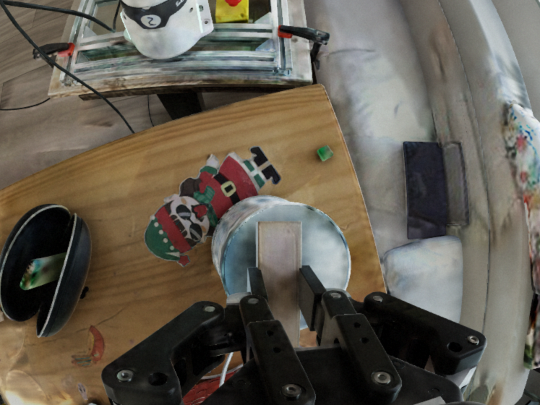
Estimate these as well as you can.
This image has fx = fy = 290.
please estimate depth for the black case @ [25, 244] ~10.4 in.
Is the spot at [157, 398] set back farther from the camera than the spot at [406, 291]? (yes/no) No.
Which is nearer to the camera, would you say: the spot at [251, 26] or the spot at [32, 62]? The spot at [251, 26].
